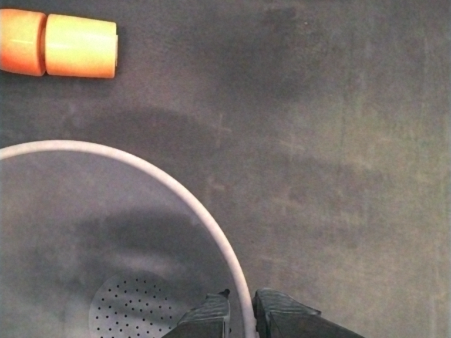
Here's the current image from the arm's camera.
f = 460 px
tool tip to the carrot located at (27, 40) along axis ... 14.3 centimeters.
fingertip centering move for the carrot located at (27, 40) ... 11.6 centimeters to the left, then 7.1 centimeters up.
